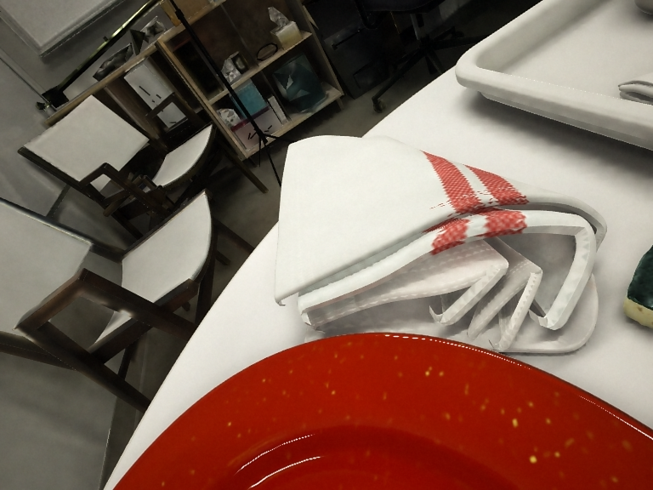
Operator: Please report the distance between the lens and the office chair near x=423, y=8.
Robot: 59.0 inches.
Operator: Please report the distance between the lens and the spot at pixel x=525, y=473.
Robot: 4.1 inches.
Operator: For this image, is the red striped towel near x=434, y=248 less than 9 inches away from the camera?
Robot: Yep.
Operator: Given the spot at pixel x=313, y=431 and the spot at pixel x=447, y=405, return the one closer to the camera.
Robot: The spot at pixel x=447, y=405.
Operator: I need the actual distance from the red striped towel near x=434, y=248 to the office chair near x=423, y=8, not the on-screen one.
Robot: 68.7 inches.
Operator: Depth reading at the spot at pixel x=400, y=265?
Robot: 5.6 inches.
